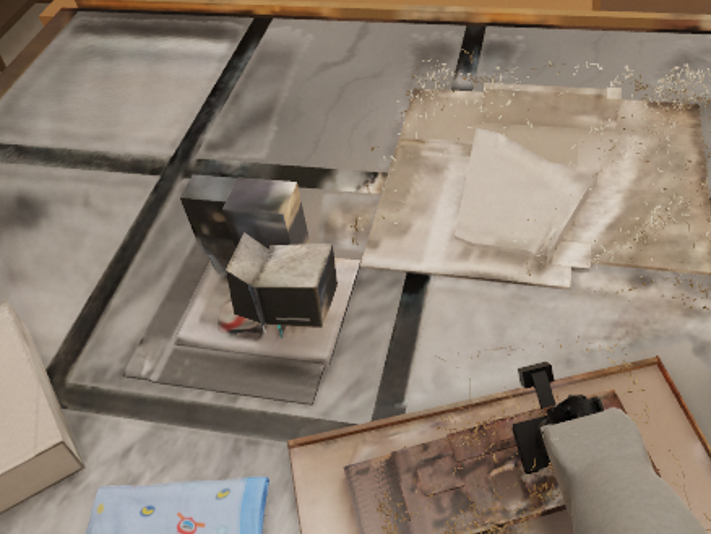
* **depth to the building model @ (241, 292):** 1.20 meters
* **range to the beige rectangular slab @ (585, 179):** 1.45 meters
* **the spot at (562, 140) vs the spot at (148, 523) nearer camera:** the spot at (148, 523)
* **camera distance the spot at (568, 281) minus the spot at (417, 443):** 0.19 meters
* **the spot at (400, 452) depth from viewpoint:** 1.10 meters
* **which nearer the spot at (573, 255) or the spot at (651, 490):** the spot at (651, 490)
